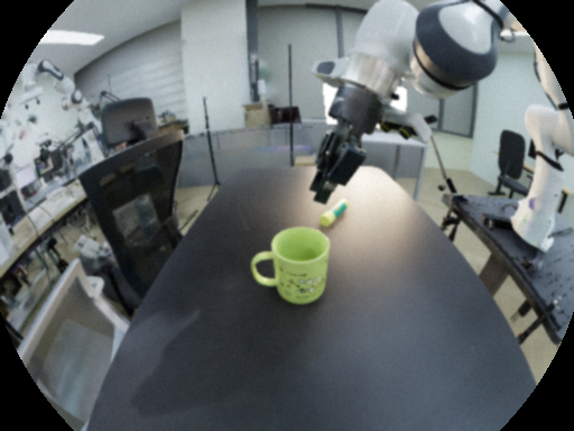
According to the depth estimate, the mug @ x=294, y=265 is 27.1 cm from the camera.
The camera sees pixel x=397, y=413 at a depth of 14.5 cm.
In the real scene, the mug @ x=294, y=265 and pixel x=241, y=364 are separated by 15.9 cm, point to point.
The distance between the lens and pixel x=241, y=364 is 22.8 cm.
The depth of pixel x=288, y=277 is 28.9 cm.
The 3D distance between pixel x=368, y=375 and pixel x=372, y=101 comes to 36.0 cm.
